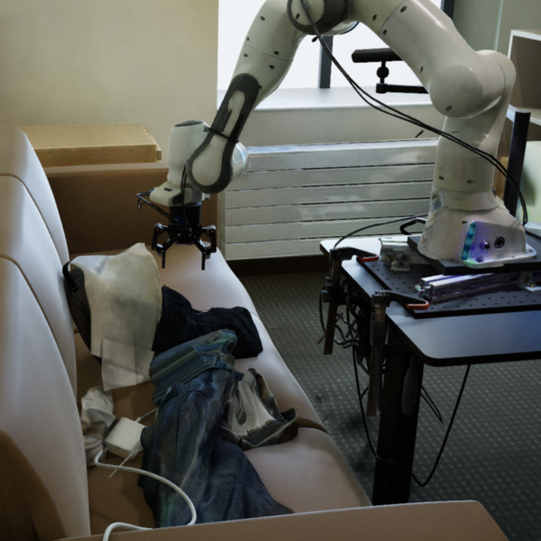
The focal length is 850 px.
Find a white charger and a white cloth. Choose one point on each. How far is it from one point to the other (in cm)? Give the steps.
White charger: pixel (123, 445), depth: about 170.0 cm
White cloth: pixel (130, 337), depth: about 189.9 cm
Gap in the image plane: about 19.7 cm
Depth gap = 189.9 - 170.0 = 19.9 cm
Distance = sqrt(gap in the image plane^2 + depth gap^2) = sqrt(19.7^2 + 19.9^2) = 28.0 cm
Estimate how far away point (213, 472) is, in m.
1.519
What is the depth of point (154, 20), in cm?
330.5
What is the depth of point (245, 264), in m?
3.711
